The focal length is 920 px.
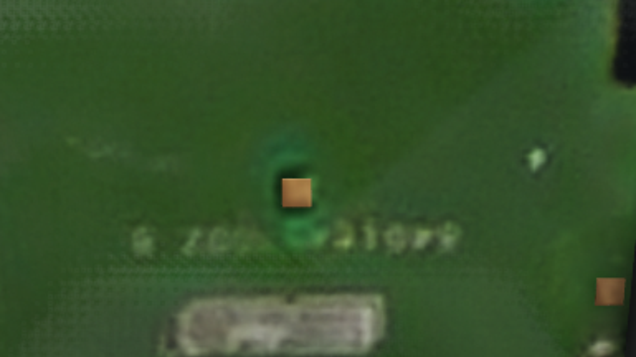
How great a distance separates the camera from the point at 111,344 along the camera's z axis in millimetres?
82

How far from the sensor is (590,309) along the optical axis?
0.268ft

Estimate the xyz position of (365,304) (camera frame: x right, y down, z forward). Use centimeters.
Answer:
(0.4, 1.1, 8.1)

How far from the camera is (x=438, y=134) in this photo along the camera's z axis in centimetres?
7.8

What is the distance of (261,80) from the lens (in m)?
0.077

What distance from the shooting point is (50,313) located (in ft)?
0.265

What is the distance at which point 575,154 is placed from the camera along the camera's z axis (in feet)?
0.258

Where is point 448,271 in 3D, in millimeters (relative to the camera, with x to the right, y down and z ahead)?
(11, 8, 81)

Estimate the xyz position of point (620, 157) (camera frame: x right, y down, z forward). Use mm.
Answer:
(26, -2, 79)

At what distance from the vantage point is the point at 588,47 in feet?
0.252

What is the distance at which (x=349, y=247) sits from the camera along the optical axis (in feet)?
0.263

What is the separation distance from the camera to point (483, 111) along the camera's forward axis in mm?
78

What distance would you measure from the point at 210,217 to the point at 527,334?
0.099 ft
